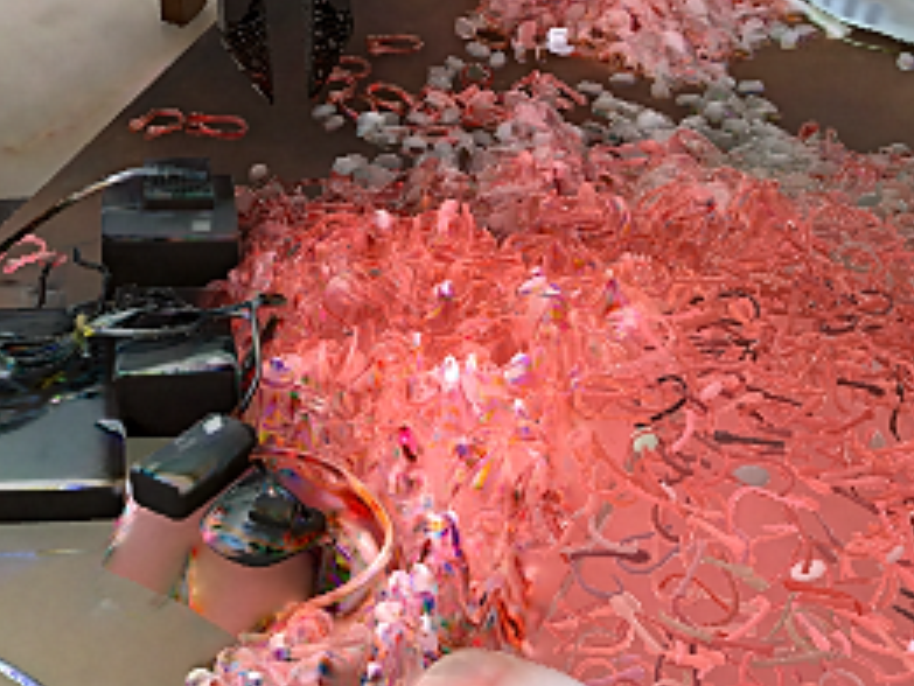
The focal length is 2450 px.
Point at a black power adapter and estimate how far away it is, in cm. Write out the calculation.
Position in the image: (201, 463)
Opposite edges: (140, 504), (255, 429)
Apparent size = sqrt((255 - 140)^2 + (504 - 429)^2) = 137 px
Actual size ≈ 7.1 cm
Depth = focal length * actual size / apparent size = 2450 * 7.1 / 137 = 127.0 cm
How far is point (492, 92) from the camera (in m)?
1.557
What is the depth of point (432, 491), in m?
1.195
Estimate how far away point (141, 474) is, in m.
1.190
